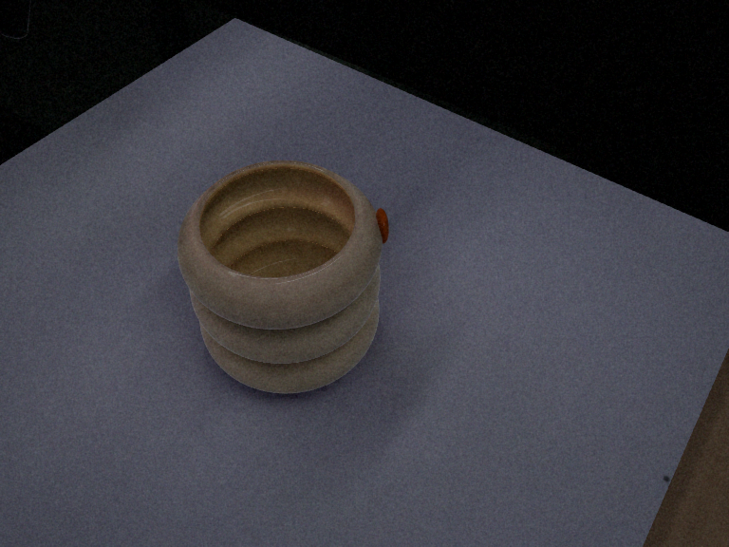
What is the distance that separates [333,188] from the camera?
14.73 inches

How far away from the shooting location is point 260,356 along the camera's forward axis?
0.337m

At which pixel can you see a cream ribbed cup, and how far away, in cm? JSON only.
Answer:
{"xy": [299, 298], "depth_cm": 30.8}

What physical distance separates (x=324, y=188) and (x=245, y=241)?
62mm

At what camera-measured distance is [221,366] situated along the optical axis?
0.368 meters

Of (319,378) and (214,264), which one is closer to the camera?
(214,264)

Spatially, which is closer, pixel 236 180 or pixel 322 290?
pixel 322 290

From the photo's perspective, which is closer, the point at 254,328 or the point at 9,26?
the point at 9,26

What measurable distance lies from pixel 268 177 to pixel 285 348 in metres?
0.104

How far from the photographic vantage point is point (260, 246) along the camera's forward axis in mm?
417

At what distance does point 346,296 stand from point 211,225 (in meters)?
0.097

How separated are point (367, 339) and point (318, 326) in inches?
1.97

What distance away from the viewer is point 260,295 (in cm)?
30.6

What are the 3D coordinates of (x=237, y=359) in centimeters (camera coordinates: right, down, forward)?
(-6.9, 4.7, 35.7)

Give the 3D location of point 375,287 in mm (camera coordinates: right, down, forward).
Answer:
(6, 7, 356)

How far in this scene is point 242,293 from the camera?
30.7cm

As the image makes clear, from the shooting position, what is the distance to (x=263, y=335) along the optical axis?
329 millimetres

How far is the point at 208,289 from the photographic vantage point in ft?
1.027
